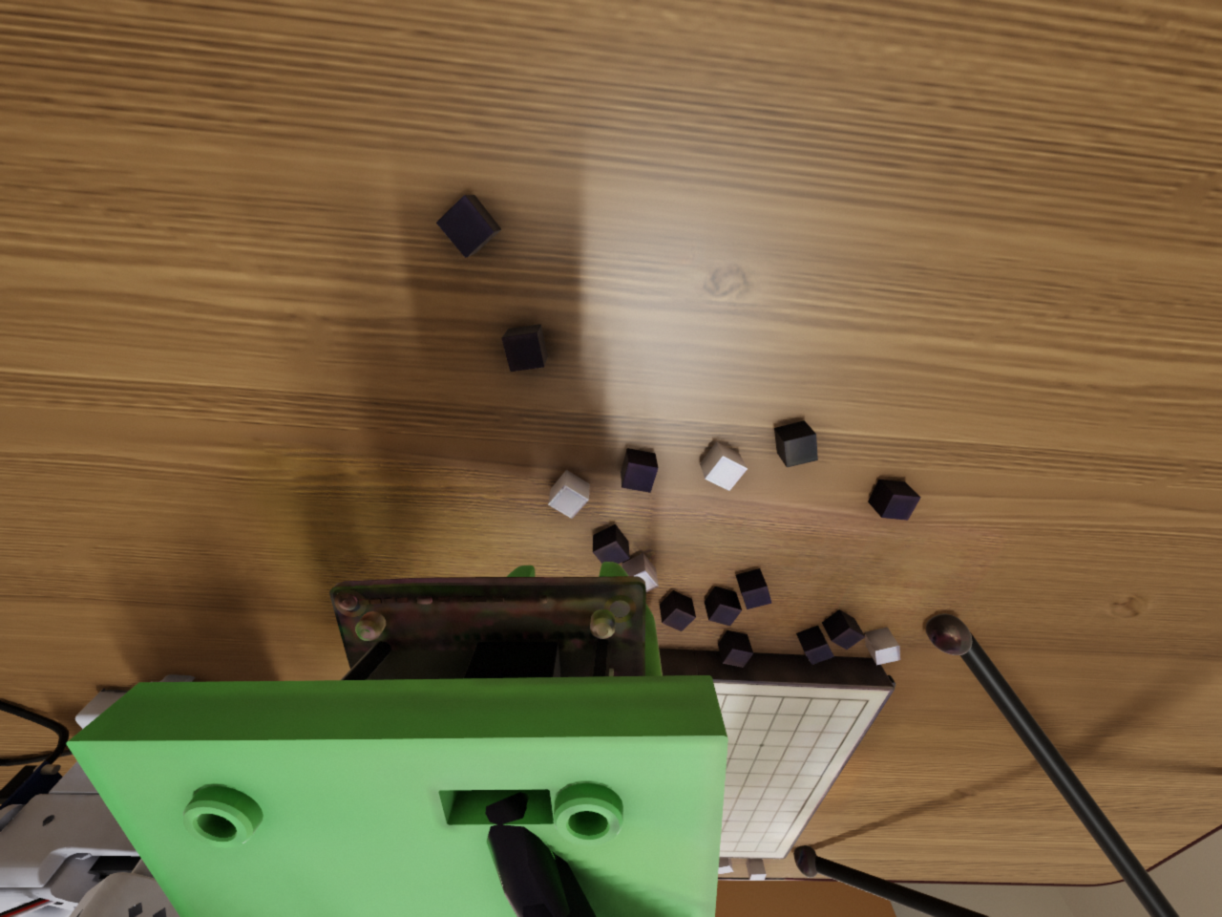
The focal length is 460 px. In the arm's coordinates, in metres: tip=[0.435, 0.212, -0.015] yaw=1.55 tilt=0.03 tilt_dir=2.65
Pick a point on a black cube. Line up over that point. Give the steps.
Black cube: at (523, 346)
Going straight down, the gripper lands at: (584, 493)
Error right in the picture ~ -0.016 m
Error up in the picture ~ 0.061 m
Picture right, in the arm's axes = (cos(yaw), sin(yaw)) = (cos(1.55), sin(1.55)) = (0.021, 1.000)
Picture up, in the arm's axes = (-sin(yaw), cos(yaw)) = (-1.000, 0.021)
Move = error right * picture right + error up * picture up = -0.016 * (0.021, 1.000) + 0.061 * (-1.000, 0.021) = (-0.061, -0.015) m
New position = tip + move = (0.435, 0.212) + (-0.061, -0.015) = (0.374, 0.197) m
Distance to move = sqrt((-0.061)**2 + (-0.015)**2) = 0.063 m
Lined up already (within 0.02 m)? 0.063 >= 0.02, so no
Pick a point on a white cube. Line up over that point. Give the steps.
White cube: at (726, 460)
Going straight down, the gripper lands at: (584, 493)
Error right in the picture ~ 0.050 m
Error up in the picture ~ 0.020 m
Picture right, in the arm's axes = (cos(yaw), sin(yaw)) = (cos(1.55), sin(1.55)) = (0.021, 1.000)
Picture up, in the arm's axes = (-sin(yaw), cos(yaw)) = (-1.000, 0.021)
Move = error right * picture right + error up * picture up = 0.050 * (0.021, 1.000) + 0.020 * (-1.000, 0.021) = (-0.019, 0.050) m
New position = tip + move = (0.435, 0.212) + (-0.019, 0.050) = (0.416, 0.262) m
Distance to move = sqrt((-0.019)**2 + 0.050**2) = 0.053 m
Lined up already (within 0.02 m)? 0.053 >= 0.02, so no
